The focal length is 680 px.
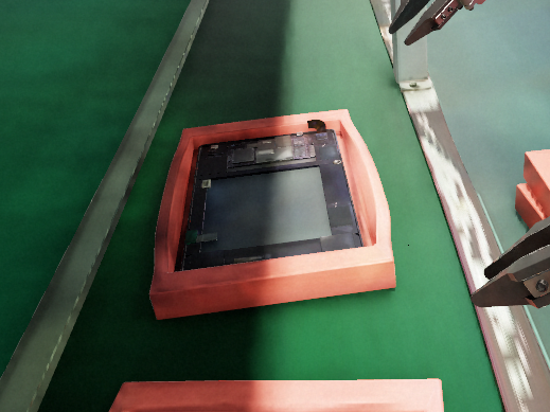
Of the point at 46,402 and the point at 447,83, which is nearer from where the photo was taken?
the point at 46,402

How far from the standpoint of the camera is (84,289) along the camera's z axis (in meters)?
0.645

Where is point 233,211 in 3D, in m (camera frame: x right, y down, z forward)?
(-0.042, 0.005, 0.707)

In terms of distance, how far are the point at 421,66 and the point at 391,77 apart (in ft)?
0.218

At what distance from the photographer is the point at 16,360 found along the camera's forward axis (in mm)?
571

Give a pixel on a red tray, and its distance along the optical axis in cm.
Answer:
(296, 279), 58.3 cm

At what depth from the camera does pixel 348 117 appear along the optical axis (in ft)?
2.737

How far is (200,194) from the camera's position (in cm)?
74.0

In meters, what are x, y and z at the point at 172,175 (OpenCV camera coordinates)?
(-0.113, -0.034, 0.764)

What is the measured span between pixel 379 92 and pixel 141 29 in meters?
0.598

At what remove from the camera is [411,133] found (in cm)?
84.2

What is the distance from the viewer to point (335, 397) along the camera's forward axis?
465 millimetres

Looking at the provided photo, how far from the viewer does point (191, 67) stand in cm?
114.7

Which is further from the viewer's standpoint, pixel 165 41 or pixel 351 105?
pixel 165 41

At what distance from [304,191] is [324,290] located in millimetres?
159

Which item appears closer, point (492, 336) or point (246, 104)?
point (492, 336)

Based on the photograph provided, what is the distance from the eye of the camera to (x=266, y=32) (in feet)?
4.144
